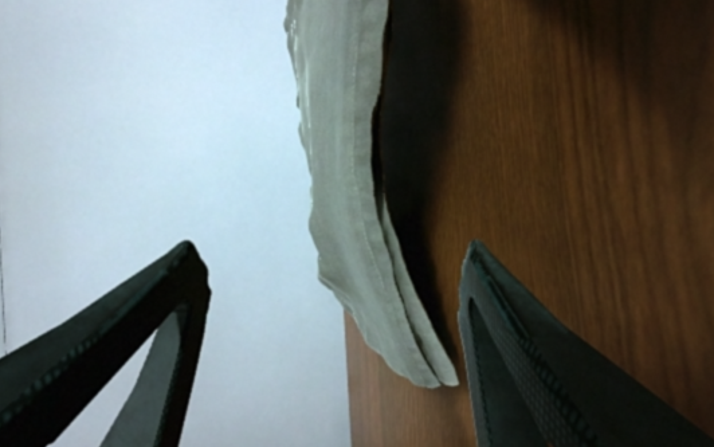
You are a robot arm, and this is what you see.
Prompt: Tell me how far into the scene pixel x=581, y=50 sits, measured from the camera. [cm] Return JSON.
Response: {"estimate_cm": 10.5}

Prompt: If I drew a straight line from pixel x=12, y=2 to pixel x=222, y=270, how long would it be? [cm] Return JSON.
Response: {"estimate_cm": 36.1}

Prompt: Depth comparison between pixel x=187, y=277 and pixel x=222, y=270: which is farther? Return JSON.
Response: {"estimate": "pixel x=222, y=270"}

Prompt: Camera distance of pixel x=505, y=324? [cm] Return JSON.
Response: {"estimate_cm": 6.6}

